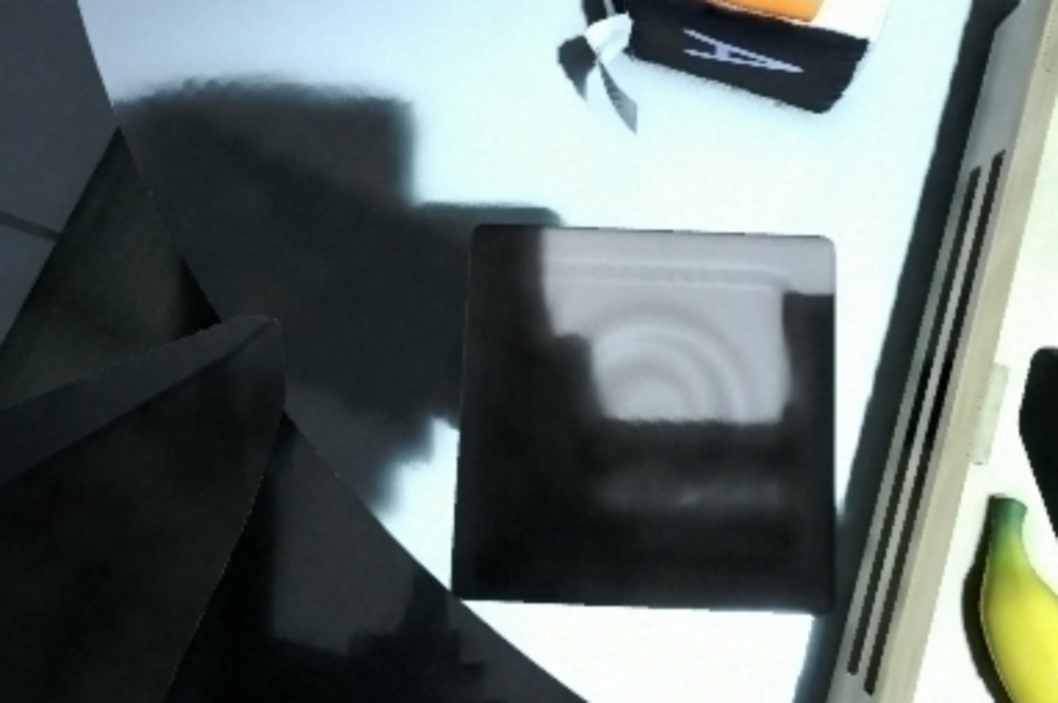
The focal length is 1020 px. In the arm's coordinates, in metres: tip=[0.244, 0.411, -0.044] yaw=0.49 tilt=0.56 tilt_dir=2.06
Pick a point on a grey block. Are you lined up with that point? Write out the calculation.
Grey block: pixel (721, 438)
Going straight down, the gripper lands at: (637, 391)
Error right in the picture ≈ 0.012 m
Error up in the picture ≈ -0.007 m
Picture right, in the arm's axes = (cos(yaw), sin(yaw)) = (cos(0.49), sin(0.49)) = (0.882, 0.471)
Picture up, in the arm's axes = (-sin(yaw), cos(yaw)) = (-0.471, 0.882)
Move = error right × picture right + error up × picture up = 0.012 × (0.882, 0.471) + (-0.007) × (-0.471, 0.882) = (0.014, -0.001) m
Goal = tip + move = (0.244, 0.411) + (0.014, -0.001) = (0.258, 0.410) m
Length of the move = √(0.014² + (-0.001)²) = 0.014 m
Lined up (within 0.02 m)? 0.014 < 0.02, so yes
